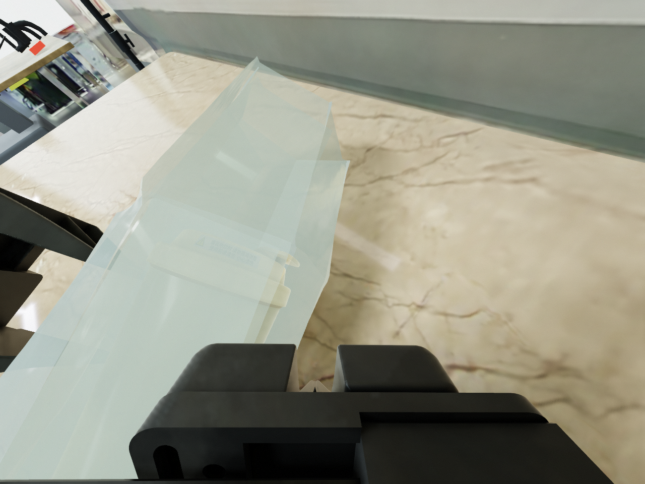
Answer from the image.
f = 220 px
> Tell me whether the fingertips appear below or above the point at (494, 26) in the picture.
In the picture, the fingertips are below the point at (494, 26).
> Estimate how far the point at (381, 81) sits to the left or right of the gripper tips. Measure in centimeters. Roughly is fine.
Should be 8 cm to the right.
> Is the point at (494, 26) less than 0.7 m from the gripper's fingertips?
yes
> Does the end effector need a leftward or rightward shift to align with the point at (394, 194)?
Pretty sure it's right.
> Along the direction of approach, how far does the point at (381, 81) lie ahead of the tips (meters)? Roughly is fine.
About 0.20 m along the axis.
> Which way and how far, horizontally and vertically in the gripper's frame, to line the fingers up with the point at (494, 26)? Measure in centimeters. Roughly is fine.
The gripper should go 13 cm to the right and 23 cm up.
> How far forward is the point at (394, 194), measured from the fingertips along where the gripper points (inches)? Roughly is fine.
4 in.
